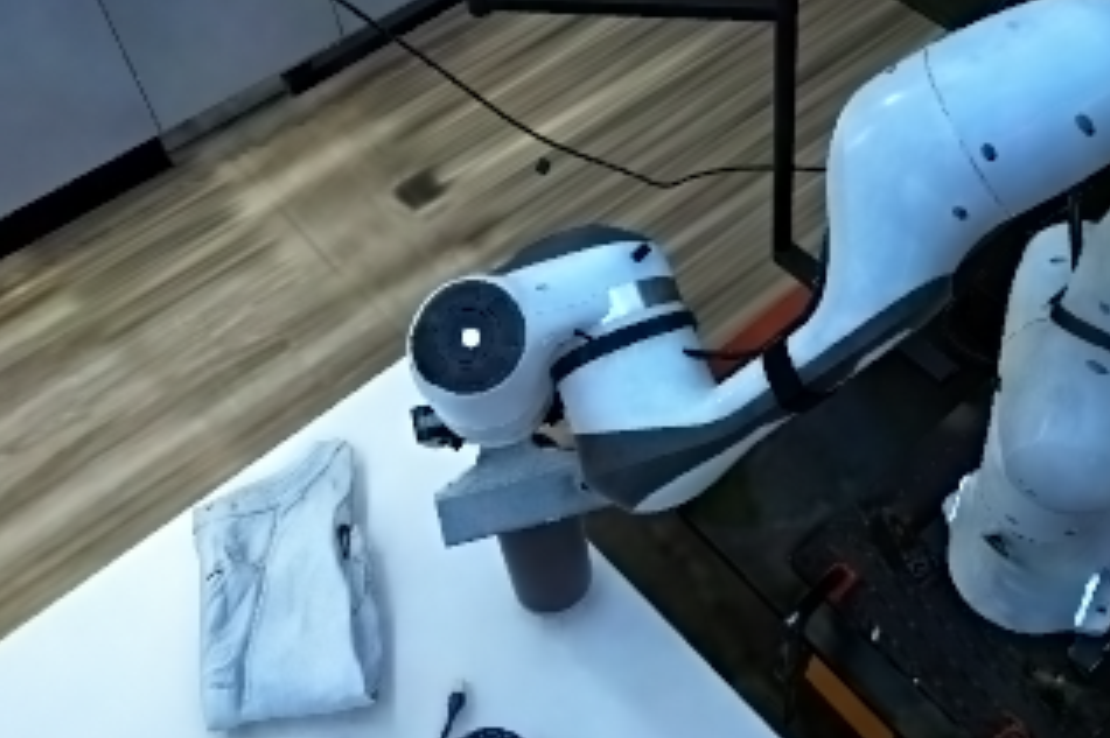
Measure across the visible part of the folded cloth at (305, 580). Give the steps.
Physical size ≈ 17.3 cm
Edge pixels: (199, 593), (374, 573)
Size in pixels = √((374 - 199)² + (593 - 573)²) = 176 px
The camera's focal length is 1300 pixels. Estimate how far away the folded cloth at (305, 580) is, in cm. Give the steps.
Distance = focal length · physical size / size in pixels = 1300 · 17.3 / 176 = 127.8 cm
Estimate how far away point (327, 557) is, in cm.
134.0
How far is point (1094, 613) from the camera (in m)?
1.22
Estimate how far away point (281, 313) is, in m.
2.58
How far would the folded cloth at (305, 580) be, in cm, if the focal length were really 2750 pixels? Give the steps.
Distance = focal length · physical size / size in pixels = 2750 · 17.3 / 176 = 270.3 cm
